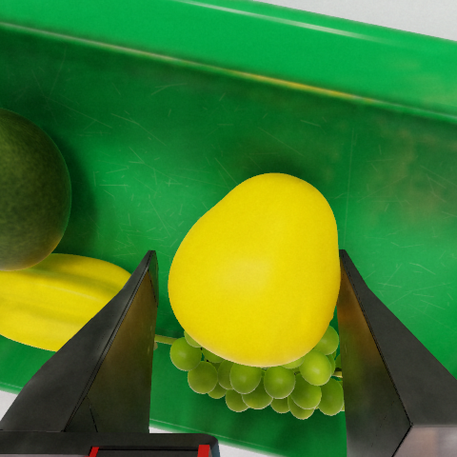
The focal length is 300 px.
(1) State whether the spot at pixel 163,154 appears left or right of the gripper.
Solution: From what I can see, left.
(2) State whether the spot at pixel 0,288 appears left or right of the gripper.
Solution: From what I can see, left.
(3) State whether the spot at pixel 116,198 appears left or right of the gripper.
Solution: From what I can see, left.
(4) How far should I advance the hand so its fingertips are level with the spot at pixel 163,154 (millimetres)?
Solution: 33 mm ahead.
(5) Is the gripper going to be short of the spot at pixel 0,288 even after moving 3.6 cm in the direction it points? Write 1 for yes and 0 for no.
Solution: 0
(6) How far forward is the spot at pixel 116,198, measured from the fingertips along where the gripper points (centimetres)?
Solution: About 4.0 cm, forward only.
